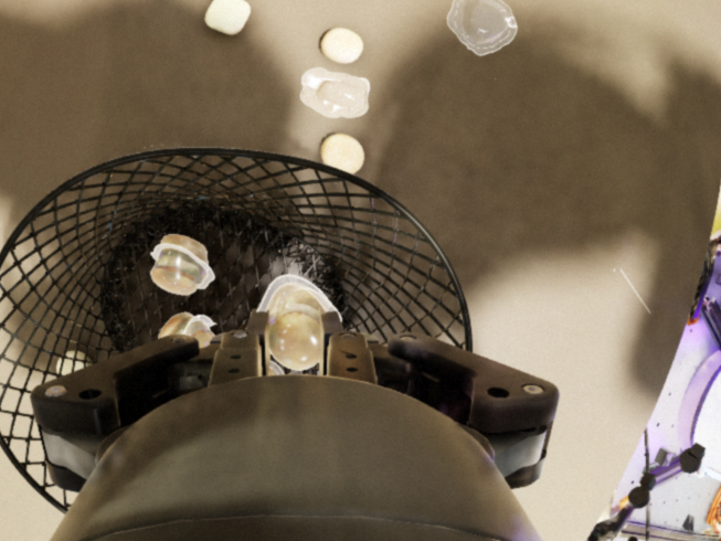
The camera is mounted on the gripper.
Q1. Camera distance of the small clear plastic wrapper near 480,31? Answer in a sentence.
A1. From where the picture was taken, the small clear plastic wrapper near 480,31 is about 27.4 cm away.

Q2. 10 cm — is pixel 399,19 closer than that to the camera?
A2. No

Q3. Let me know the depth of pixel 647,431. Answer in a sentence.
A3. Pixel 647,431 lies at roughly 46.8 cm from the camera.

Q4. I'm trying to tell which is farther from the camera, pixel 126,197 or pixel 674,321. Answer in a sentence.
A4. Between pixel 126,197 and pixel 674,321, the greater distance from the camera belongs to pixel 674,321.

Q5. How far apart, point to point, are the small clear plastic wrapper near 480,31 and pixel 120,327? Answer in a sentence.
A5. The estimated distance from pixel 120,327 to the small clear plastic wrapper near 480,31 is 28.6 cm.

Q6. Work out how far pixel 637,57 is from the camera's viewpoint. Answer in a sentence.
A6. The z-distance from the camera to pixel 637,57 is 33.7 cm.

Q7. Verify: pixel 120,327 has smaller depth from the camera than pixel 592,141.
A7. Yes

